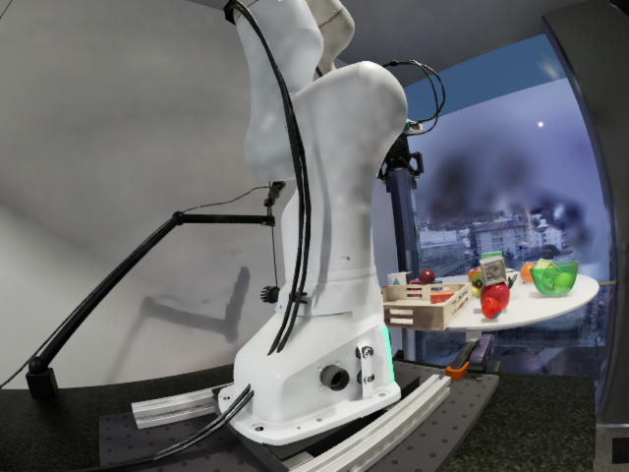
**Question:** camera to the small red strawberry near (488, 306) distance pls
**Answer:** 47.3 centimetres

**Question:** What's the depth to the grey toy block near (491, 269)?
**Answer:** 52.9 centimetres

**Question:** dist pixel (285, 26) to the green bowl near (554, 279)?
**Answer:** 76.5 centimetres

**Question:** From this vantage point, how far off is the wooden box near (409, 307)?
**Answer:** 53.3 centimetres

**Question:** In three-dimensional space, how far apart are the grey toy block near (491, 269) and the small red strawberry near (488, 306)?
**Answer:** 9.7 centimetres

